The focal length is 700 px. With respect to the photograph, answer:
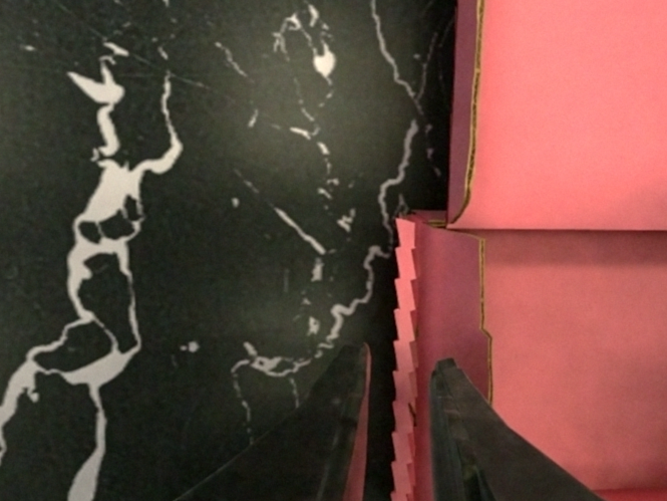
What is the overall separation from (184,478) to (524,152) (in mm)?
122

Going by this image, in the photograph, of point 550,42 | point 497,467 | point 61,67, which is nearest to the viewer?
point 497,467

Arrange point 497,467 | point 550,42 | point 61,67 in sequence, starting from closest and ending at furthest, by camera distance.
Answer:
1. point 497,467
2. point 550,42
3. point 61,67

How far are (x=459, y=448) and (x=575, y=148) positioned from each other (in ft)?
0.294

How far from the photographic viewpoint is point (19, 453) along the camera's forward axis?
18.8 cm

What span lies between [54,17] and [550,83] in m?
0.122

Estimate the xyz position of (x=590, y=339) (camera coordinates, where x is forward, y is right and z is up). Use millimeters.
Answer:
(191, 71, -25)

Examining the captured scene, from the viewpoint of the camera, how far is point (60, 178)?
18.0cm

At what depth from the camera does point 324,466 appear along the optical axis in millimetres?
89

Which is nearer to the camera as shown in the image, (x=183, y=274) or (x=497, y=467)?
(x=497, y=467)

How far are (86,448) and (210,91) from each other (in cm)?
9.8

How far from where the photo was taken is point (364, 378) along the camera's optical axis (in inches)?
4.75

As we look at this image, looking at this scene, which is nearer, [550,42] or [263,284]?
[550,42]

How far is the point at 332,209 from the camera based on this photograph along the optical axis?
0.185 m

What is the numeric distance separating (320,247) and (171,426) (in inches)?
2.40

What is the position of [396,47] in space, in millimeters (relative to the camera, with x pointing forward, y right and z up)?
(181, 17, 54)

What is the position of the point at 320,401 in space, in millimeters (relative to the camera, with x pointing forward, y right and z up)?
(110, -2, -23)

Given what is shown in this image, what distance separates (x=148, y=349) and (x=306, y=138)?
0.225 ft

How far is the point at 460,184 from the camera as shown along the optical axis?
14.5 centimetres

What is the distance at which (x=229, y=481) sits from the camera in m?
0.084

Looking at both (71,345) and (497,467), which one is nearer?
(497,467)

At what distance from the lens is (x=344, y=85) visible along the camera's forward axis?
18.2cm

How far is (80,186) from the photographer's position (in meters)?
0.181
